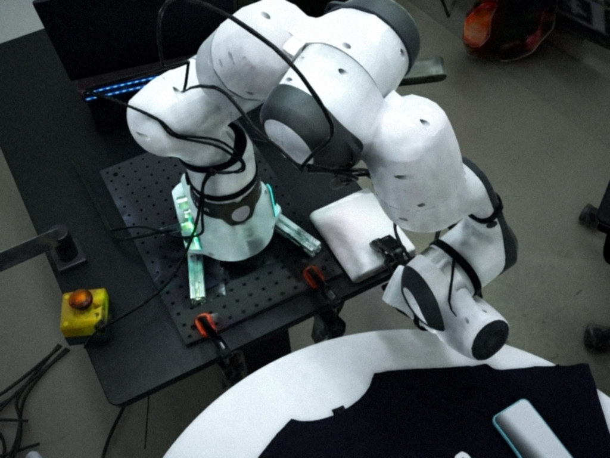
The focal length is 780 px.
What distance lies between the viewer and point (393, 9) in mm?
863

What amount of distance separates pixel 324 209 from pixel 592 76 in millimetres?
1742

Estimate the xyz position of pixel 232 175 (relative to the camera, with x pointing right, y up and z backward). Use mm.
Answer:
(-114, 84, -1223)

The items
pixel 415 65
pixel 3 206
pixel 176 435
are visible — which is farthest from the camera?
pixel 3 206

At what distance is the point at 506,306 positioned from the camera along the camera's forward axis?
2.232 m

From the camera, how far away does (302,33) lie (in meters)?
0.881

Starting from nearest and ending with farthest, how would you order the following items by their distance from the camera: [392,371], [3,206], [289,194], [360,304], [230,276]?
[392,371]
[230,276]
[289,194]
[360,304]
[3,206]

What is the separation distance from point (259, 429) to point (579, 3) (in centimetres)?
195.2

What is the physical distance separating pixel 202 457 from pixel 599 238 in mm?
1586

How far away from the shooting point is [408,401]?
1262mm

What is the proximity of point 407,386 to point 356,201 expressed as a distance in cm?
37.7

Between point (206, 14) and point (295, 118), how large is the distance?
783 millimetres

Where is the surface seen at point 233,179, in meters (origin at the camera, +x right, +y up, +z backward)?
(-0.112, 0.079, -1.232)

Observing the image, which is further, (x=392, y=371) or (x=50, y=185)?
(x=50, y=185)

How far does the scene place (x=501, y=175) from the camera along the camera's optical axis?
253.6 cm

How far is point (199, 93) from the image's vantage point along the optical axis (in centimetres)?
109.0

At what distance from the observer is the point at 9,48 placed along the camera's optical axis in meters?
1.855

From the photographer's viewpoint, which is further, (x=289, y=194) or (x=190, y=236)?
(x=289, y=194)

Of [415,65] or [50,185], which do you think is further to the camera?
[50,185]

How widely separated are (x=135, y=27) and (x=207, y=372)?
1018 mm

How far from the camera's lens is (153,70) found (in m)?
1.016

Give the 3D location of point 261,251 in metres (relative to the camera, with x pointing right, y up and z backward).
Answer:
(-0.081, -0.042, -1.439)

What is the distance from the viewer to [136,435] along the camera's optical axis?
203.9cm
